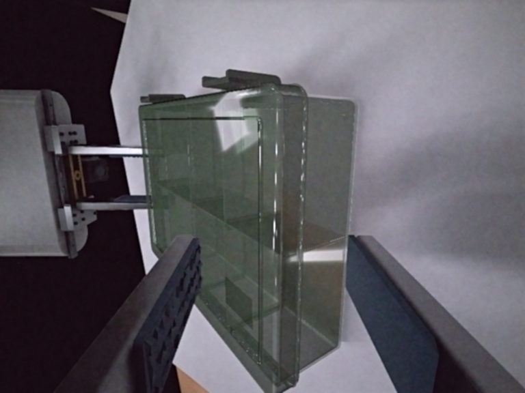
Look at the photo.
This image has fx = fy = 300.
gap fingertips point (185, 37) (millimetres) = 246
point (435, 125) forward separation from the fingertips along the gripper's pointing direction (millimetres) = 12
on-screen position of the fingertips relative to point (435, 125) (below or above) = below
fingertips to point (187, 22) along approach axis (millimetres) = 196
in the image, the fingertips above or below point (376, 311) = above
